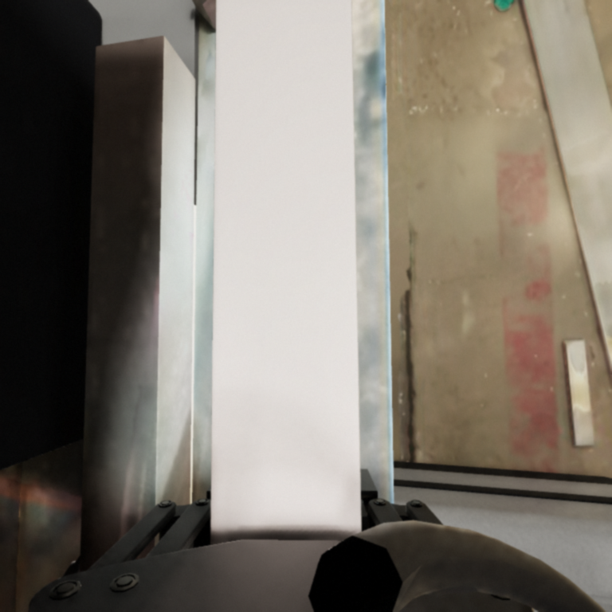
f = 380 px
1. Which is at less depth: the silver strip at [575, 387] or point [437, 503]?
point [437, 503]
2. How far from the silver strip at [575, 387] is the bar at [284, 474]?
approx. 97.2 cm
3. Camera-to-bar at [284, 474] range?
approx. 9.8 cm
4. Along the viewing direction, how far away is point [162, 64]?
approx. 15.3 cm
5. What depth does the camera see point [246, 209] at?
approx. 10.3 cm
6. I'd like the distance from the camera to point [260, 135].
approx. 10.5 cm
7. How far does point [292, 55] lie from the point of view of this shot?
approx. 10.7 cm
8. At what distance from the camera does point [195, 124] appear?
approx. 18.2 cm
